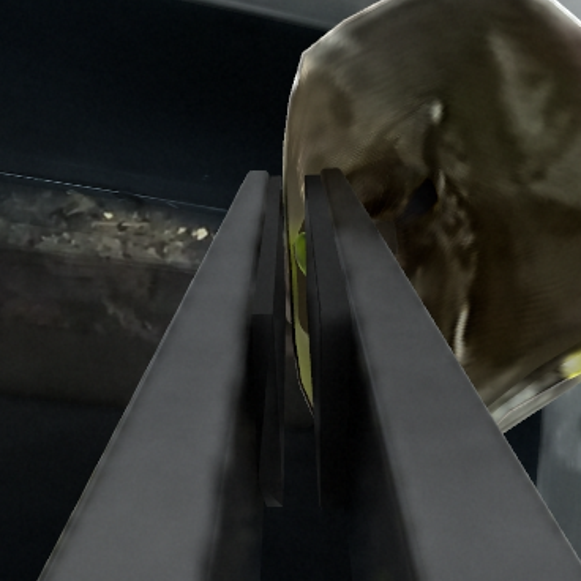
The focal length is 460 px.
range delta the spot at [289, 10] minus the spot at [439, 307] (mm) = 26
the spot at [11, 256] distance from viewpoint (mm) = 310
the spot at [84, 63] minus the spot at [548, 104] depth (mm) = 103
distance camera to the spot at [188, 506] (mm) = 25
